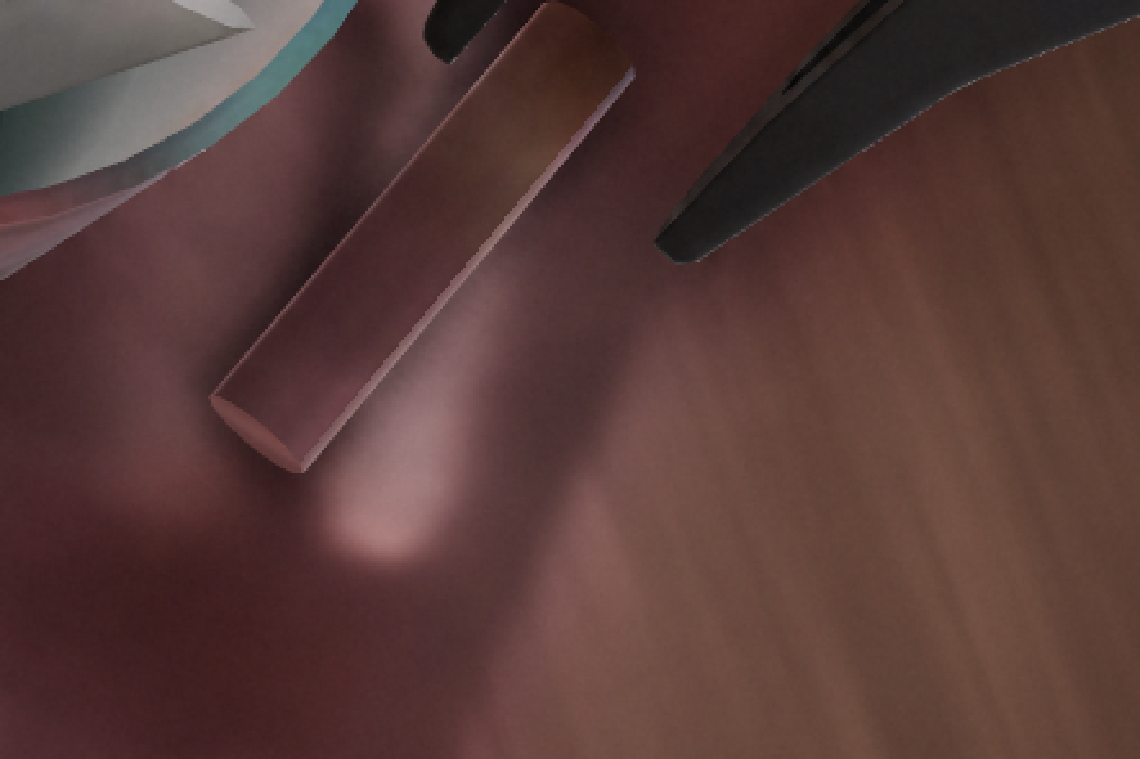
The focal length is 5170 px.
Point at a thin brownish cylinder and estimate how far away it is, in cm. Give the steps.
Pixel: (485, 140)
Edge pixels: (249, 442), (599, 25)
Apparent size = sqrt((599 - 249)^2 + (442 - 25)^2) = 544 px
True size ≈ 4.6 cm
Depth = focal length * true size / apparent size = 5170 * 4.6 / 544 = 43.7 cm
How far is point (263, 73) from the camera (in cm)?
29.2
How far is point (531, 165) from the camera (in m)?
0.433
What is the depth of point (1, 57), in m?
0.335
